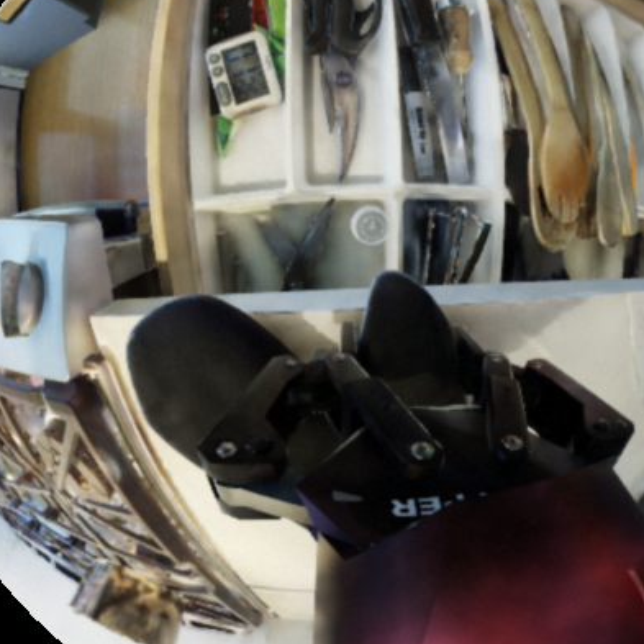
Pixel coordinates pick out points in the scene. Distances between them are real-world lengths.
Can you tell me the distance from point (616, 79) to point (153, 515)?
0.658 meters

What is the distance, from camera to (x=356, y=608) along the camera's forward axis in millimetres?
33

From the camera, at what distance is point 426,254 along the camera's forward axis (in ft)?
0.950

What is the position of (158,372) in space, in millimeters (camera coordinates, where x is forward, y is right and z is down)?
(144, -83, 27)

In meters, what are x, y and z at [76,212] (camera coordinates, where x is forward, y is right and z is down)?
(0.288, -0.305, -0.122)

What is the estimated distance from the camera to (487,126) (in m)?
0.223

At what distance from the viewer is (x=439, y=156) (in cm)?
26.3

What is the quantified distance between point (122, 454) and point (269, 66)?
352mm

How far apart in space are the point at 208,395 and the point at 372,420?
9.5 centimetres

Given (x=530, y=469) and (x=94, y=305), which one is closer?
(x=530, y=469)

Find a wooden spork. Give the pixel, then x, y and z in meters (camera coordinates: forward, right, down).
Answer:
(567, 151), at (0.187, 0.214, -0.147)

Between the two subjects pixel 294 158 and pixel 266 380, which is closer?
pixel 266 380

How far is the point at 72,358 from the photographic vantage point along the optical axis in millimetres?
169

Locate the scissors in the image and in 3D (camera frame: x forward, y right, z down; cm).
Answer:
(354,48), at (20.7, 2.2, -24.5)

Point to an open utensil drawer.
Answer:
[161, 166]

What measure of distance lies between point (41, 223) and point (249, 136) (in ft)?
0.680

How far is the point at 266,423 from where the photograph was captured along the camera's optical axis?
0.086 metres

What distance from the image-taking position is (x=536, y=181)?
8.09 inches

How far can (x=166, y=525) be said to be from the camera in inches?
9.13

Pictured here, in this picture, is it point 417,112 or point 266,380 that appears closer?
point 266,380
